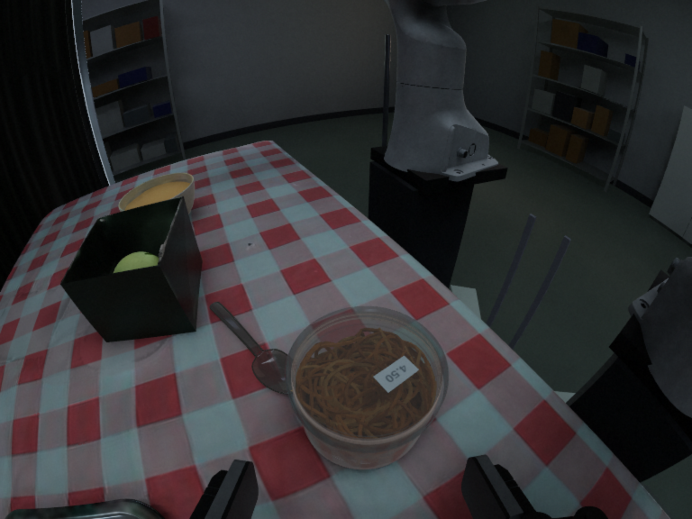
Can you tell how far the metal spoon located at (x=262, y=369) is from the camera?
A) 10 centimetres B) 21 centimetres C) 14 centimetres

B

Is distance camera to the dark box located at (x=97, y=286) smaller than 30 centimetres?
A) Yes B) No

A

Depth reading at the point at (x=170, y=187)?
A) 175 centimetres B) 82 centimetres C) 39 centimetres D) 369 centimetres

C

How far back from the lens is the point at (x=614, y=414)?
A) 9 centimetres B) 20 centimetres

B

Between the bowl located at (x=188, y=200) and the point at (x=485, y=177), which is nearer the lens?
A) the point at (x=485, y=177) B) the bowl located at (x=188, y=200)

B

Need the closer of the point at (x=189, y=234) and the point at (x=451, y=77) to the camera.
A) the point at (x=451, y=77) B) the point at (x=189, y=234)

B

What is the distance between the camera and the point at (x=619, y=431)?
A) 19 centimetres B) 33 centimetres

A

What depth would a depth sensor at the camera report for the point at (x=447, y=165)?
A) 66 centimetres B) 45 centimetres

B

